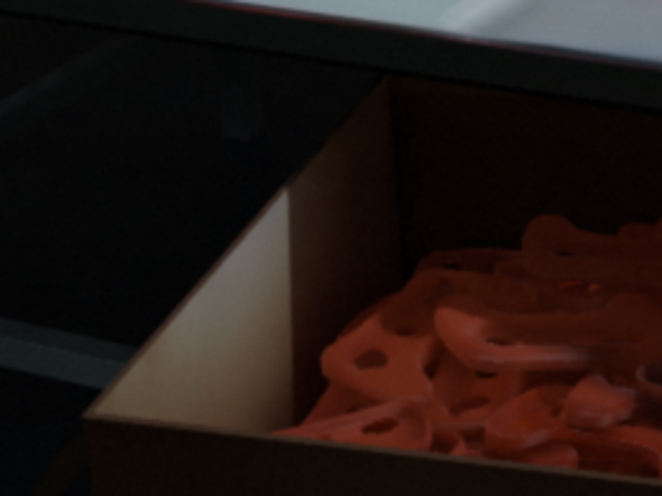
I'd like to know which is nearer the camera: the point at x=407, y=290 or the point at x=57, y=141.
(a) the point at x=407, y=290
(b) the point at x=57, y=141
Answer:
a
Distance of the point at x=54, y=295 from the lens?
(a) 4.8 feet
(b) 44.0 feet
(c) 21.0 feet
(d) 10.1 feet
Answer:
d
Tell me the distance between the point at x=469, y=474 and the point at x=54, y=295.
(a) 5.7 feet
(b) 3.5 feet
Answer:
a
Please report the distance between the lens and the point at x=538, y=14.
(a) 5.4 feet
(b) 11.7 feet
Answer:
a
